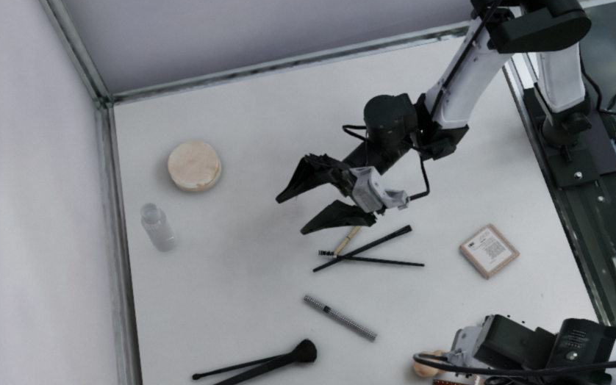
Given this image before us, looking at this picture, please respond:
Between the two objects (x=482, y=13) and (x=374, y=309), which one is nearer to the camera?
(x=482, y=13)

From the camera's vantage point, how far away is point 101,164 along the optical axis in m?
1.440

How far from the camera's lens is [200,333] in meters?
1.259

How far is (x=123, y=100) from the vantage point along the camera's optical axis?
1540 mm

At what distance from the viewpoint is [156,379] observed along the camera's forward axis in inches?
48.42

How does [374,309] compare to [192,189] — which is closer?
[374,309]

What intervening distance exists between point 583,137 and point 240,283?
24.75 inches

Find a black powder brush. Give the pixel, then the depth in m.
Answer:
(306, 351), 1.212 m

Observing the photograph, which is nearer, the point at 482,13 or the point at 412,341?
the point at 482,13

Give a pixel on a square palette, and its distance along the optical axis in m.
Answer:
(492, 246), 1.280 m

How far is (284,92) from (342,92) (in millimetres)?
106

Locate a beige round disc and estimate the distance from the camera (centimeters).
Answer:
(201, 165), 136.4 centimeters

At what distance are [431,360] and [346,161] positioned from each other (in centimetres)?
31.9

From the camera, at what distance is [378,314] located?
1255mm

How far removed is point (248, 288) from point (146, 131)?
0.360 meters

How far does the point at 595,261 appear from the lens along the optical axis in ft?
4.165

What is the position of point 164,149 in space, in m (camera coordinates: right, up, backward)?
(-0.255, 0.076, -1.421)

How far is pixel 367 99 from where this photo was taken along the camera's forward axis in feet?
4.731

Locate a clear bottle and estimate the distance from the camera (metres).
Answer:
[157,235], 1.268 metres

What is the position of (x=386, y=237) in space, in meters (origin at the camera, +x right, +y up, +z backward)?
(0.128, -0.074, -1.305)

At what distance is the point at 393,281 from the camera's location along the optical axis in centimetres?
127.9

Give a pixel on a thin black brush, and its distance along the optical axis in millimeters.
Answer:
(196,375), 1222 millimeters
